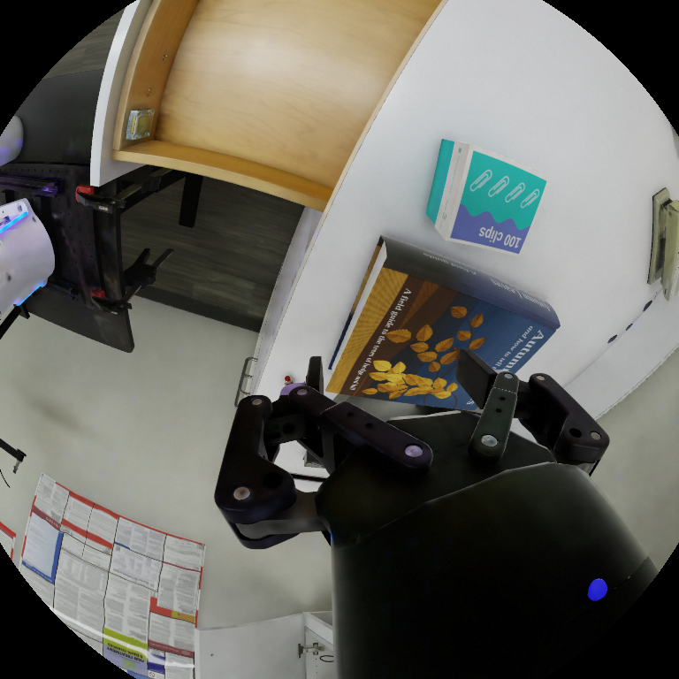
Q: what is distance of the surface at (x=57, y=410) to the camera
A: 0.633 metres.
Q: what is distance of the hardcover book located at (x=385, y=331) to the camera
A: 0.260 metres.
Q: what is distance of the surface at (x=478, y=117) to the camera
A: 0.147 metres.
